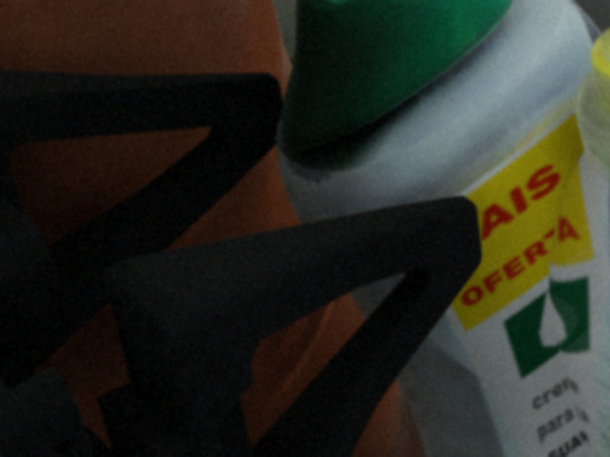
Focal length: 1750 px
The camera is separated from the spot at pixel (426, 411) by 15.3 in.
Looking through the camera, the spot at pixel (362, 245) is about 11.5 in away.
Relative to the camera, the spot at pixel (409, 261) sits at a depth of 11.9 in.
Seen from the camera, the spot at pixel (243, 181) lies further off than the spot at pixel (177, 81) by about 2.5 in.
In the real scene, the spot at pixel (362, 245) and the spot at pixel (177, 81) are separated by 2.8 in, point to point.
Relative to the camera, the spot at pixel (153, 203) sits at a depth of 14.0 in.
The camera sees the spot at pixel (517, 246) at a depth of 13.4 in.
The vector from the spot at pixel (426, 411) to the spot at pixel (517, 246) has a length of 2.5 in.
